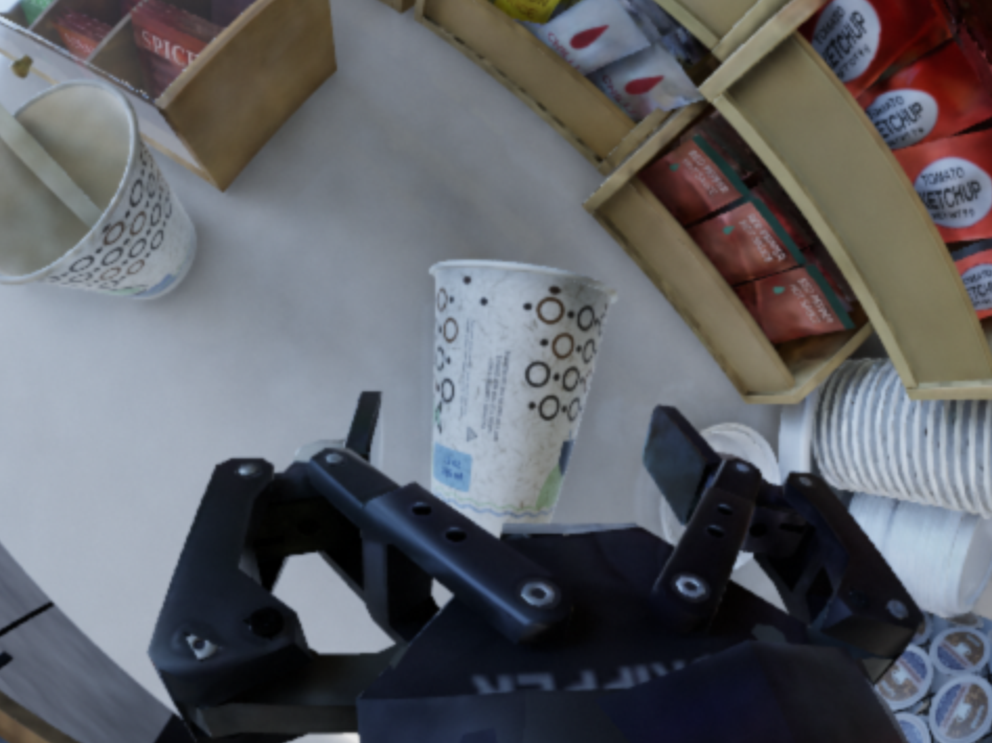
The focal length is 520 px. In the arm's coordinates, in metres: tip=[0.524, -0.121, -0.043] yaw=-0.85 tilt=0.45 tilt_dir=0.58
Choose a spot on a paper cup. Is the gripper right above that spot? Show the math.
Paper cup: at (497, 354)
Where the gripper would land: (492, 409)
Error right in the image ≈ 0.001 m
Error up in the image ≈ 0.022 m
Image right, in the arm's axes = (cos(yaw), sin(yaw)) = (cos(-0.85), sin(-0.85)) = (0.660, -0.751)
Image up, in the arm's axes = (-sin(yaw), cos(yaw)) = (0.751, 0.660)
Move = error right × image right + error up × image up = 0.001 × (0.660, -0.751) + 0.022 × (0.751, 0.660) = (0.017, 0.014) m
Goal = tip + move = (0.524, -0.121) + (0.017, 0.014) = (0.541, -0.107) m
Length of the move = √(0.017² + 0.014²) = 0.022 m
Lined up (within 0.02 m)? 0.022 ≥ 0.02, so no
